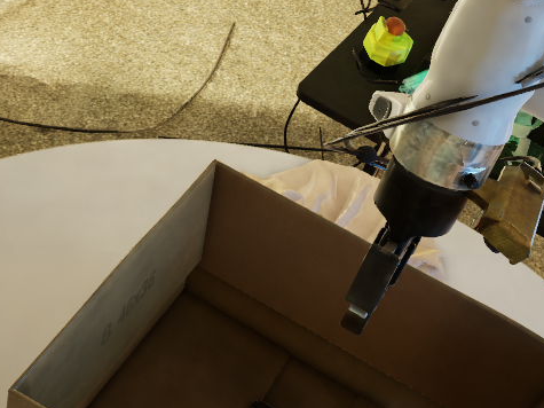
* **the stop button at (394,41) z-depth (cm):** 149.6
* **point (528,393) z-depth (cm):** 91.2
* **point (94,335) z-depth (cm):** 81.2
* **point (475,156) z-depth (cm):** 64.8
